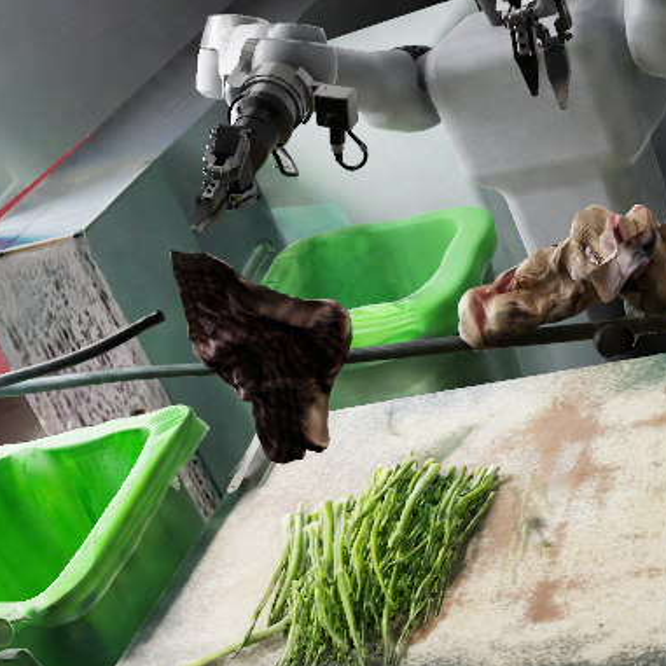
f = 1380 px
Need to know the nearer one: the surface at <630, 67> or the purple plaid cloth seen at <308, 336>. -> the purple plaid cloth seen at <308, 336>
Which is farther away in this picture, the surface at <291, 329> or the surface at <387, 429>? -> the surface at <387, 429>
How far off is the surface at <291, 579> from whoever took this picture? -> 1.77 meters
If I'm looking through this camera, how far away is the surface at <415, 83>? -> 2.03 meters
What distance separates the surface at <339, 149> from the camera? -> 1.49 meters
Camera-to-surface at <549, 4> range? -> 1.29 meters
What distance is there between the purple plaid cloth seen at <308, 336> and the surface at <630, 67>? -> 0.79 meters
